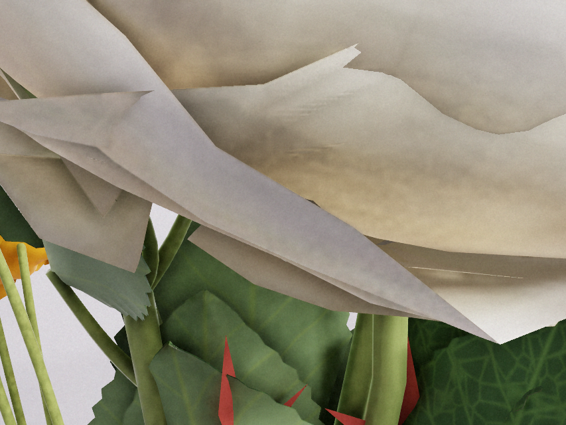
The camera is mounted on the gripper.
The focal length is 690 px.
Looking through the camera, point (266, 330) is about 9.4 cm away.
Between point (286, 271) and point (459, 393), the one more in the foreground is point (286, 271).
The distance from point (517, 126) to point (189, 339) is 5.6 cm.
